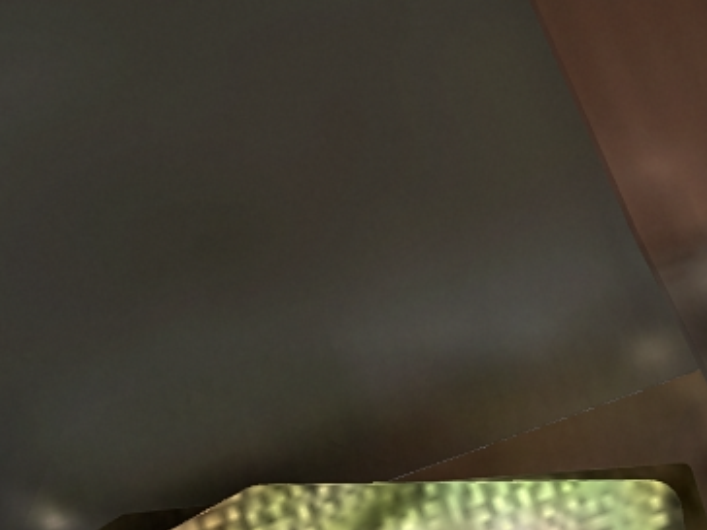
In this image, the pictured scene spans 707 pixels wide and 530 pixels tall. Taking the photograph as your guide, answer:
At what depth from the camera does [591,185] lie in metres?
0.177

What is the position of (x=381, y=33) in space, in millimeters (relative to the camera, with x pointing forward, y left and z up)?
(181, -3, 24)

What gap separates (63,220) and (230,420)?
28 millimetres

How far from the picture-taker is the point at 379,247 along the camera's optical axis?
0.578 feet

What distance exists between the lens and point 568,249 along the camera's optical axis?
17.5 centimetres

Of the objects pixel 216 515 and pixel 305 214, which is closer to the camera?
pixel 216 515

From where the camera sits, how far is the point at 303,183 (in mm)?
178

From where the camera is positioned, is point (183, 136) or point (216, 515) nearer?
point (216, 515)

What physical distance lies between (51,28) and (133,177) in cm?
1.9

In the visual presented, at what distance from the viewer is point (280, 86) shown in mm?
180

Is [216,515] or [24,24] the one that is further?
[24,24]

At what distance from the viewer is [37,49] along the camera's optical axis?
182 mm

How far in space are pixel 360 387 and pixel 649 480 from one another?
0.031 m

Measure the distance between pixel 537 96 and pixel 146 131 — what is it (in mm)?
41

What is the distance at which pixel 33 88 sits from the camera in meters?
0.182

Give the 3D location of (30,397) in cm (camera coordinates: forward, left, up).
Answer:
(17.4, 3.3, -1.4)

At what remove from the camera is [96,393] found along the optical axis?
0.572 ft

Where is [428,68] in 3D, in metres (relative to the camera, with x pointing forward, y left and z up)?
(0.180, -0.008, 0.020)

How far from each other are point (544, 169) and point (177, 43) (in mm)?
41

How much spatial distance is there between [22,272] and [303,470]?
0.118 ft

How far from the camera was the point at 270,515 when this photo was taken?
15.6cm
